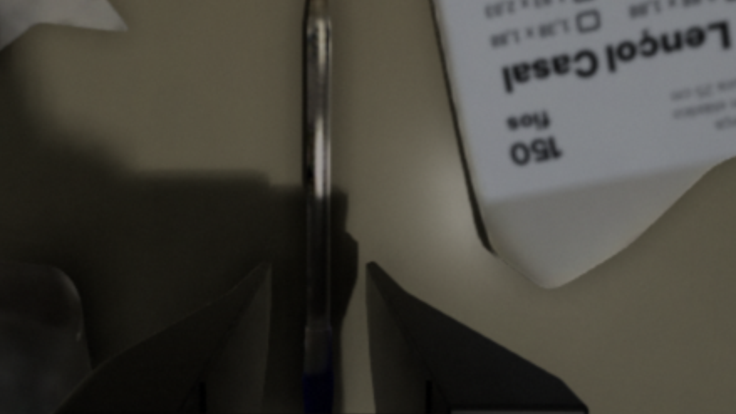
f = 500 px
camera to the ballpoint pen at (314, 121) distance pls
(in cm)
about 14.4 centimeters

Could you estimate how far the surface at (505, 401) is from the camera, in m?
about 0.076 meters

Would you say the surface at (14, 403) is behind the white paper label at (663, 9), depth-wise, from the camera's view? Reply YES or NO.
NO

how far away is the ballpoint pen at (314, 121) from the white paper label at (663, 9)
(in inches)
about 4.3 inches

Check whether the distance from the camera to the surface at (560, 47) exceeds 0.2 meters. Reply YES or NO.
NO

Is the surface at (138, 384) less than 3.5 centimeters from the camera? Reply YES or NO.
NO

